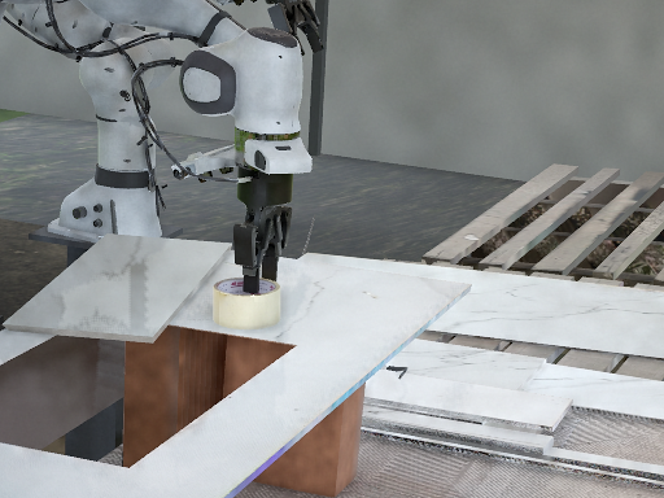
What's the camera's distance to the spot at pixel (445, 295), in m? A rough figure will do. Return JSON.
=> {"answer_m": 2.5}
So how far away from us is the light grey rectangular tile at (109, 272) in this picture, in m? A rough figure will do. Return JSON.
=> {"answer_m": 2.5}
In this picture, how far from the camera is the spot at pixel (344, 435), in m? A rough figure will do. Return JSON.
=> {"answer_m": 2.4}
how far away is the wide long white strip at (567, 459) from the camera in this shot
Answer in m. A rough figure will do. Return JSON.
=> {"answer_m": 2.6}
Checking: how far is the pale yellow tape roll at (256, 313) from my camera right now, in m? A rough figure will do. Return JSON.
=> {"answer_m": 2.3}
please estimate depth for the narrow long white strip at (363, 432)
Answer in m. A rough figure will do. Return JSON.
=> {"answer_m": 2.7}
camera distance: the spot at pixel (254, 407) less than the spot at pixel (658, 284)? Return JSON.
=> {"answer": true}
